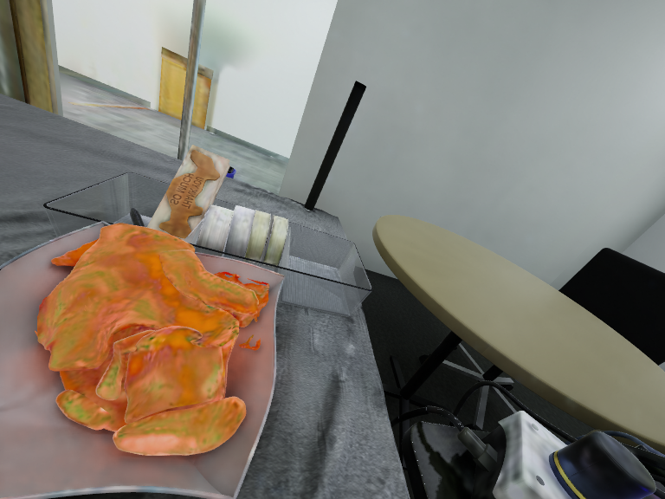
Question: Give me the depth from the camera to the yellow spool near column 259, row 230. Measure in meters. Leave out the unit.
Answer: 0.296

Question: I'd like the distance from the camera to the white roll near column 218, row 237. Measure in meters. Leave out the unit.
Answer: 0.265

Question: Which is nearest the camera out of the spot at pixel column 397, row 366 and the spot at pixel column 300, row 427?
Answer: spot at pixel column 300, row 427

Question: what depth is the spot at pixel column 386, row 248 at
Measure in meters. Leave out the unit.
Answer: 0.643

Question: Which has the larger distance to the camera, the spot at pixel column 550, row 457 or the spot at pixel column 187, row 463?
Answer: spot at pixel column 550, row 457

